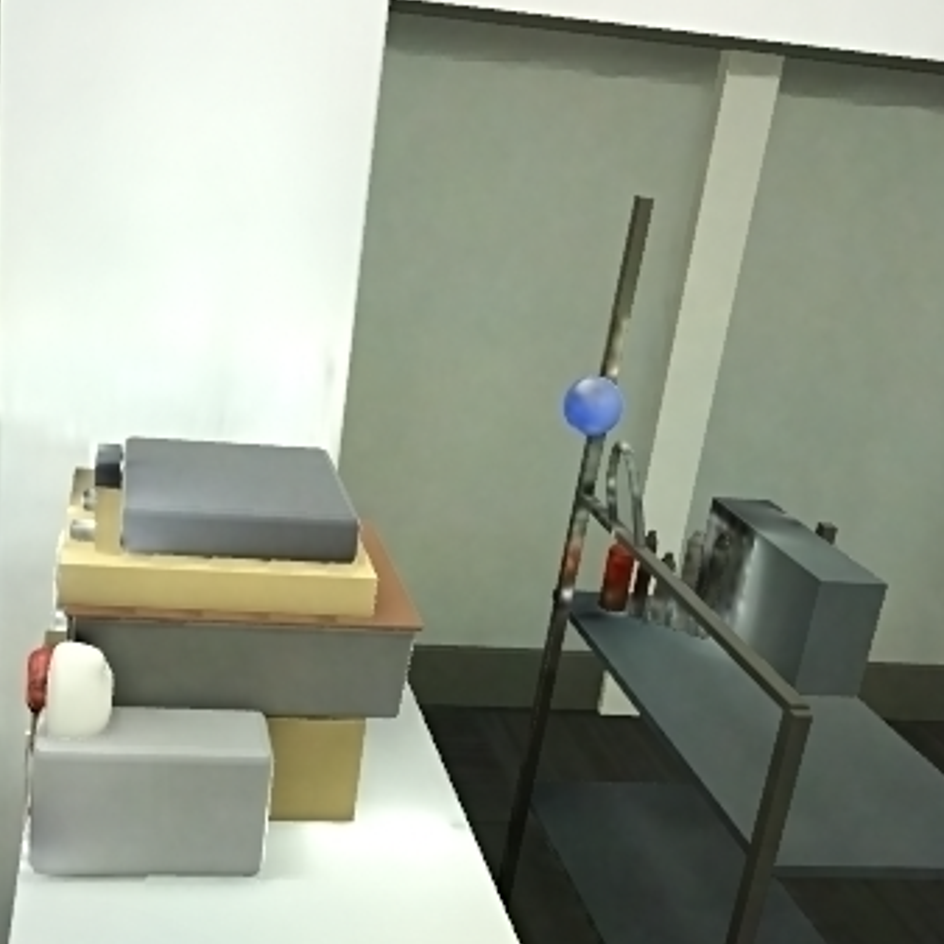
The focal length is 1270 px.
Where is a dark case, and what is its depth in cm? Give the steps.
Position in the image: (219, 509)
Edge pixels: (123, 494), (354, 506)
Size in pixels = √((354 − 123)² + (506 − 494)²) = 231 px
Real size ≈ 22.4 cm
Depth = focal length × real size ÷ size in pixels = 1270 × 22.4 ÷ 231 = 123.2 cm
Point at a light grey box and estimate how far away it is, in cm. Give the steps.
Position in the image: (222, 775)
Edge pixels: (31, 788), (270, 794)
Size in pixels = √((270 − 31)² + (794 − 788)²) = 239 px
Real size ≈ 21.7 cm
Depth = focal length × real size ÷ size in pixels = 1270 × 21.7 ÷ 239 = 115.3 cm
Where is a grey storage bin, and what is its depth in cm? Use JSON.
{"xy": [155, 663], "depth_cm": 121.2}
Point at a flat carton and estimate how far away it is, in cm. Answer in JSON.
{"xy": [308, 585], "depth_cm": 120.6}
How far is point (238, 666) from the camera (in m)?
1.224
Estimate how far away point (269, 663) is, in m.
1.226
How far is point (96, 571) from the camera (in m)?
1.176
